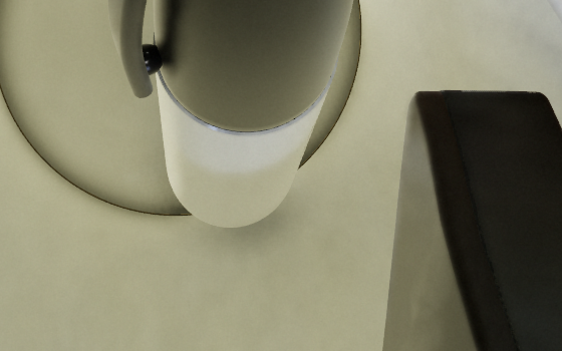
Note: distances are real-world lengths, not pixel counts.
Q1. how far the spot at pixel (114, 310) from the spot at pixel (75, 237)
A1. 19 mm.

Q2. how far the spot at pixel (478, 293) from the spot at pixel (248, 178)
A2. 125 mm.

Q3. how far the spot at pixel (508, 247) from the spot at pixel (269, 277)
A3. 159 mm.

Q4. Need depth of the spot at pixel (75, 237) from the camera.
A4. 230 mm.

